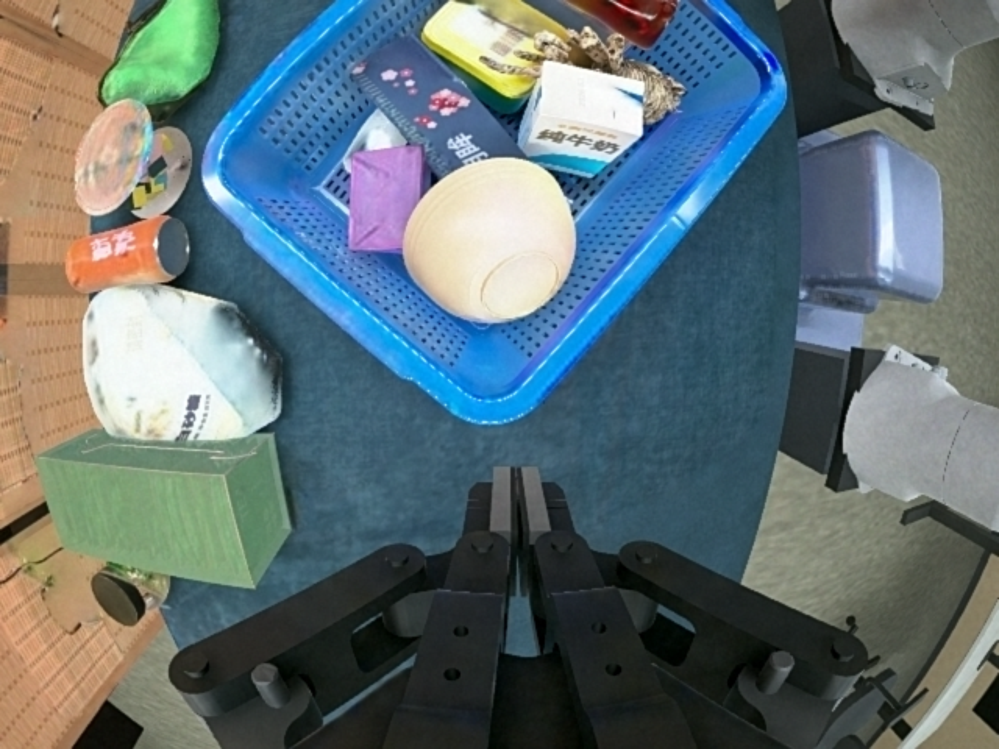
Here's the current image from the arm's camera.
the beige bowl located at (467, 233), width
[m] 0.108 m
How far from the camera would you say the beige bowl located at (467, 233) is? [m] 0.229 m
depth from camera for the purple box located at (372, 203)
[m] 0.256 m
